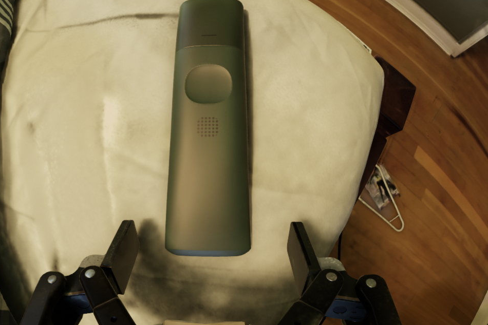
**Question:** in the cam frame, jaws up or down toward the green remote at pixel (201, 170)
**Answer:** Up

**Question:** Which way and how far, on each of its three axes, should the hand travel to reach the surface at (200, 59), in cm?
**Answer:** Left: 0.8cm, up: 9.0cm, forward: 4.5cm

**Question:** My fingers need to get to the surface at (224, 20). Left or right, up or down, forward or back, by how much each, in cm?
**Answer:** Right: 0.7cm, up: 11.8cm, forward: 6.5cm

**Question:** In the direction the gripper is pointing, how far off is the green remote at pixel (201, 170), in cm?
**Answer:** About 0.6cm

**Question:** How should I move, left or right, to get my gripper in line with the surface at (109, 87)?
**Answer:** Left

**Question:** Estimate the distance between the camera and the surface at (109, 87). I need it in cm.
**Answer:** About 16.6cm

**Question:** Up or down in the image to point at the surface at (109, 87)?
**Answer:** Up

